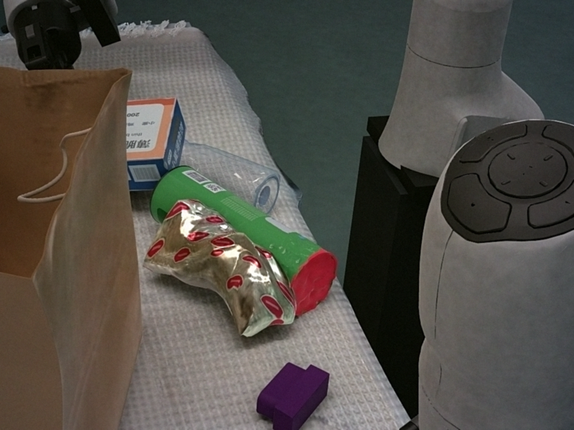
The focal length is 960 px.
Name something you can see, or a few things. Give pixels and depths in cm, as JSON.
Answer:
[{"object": "purple toy block", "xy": [293, 405], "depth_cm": 79.5}]

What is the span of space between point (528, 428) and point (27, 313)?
0.269 meters

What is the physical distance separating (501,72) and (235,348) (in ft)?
1.566

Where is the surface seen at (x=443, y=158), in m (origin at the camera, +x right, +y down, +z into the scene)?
(0.183, -0.066, 1.119)

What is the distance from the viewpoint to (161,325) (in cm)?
90.6

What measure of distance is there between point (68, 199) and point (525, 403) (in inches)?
11.77

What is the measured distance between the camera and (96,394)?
0.694m

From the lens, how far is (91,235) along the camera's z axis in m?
0.659

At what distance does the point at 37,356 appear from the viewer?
1.778ft

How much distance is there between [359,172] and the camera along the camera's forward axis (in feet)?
4.164

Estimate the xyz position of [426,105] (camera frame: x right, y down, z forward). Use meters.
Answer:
(0.161, -0.126, 1.107)

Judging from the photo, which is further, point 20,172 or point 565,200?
point 20,172

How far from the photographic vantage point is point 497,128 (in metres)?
0.418

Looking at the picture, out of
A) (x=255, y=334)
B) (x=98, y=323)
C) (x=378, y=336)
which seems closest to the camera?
(x=98, y=323)

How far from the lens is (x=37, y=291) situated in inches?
20.11

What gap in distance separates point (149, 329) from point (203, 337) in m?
0.051

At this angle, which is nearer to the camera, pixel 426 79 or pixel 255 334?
pixel 255 334

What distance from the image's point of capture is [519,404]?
1.416 ft
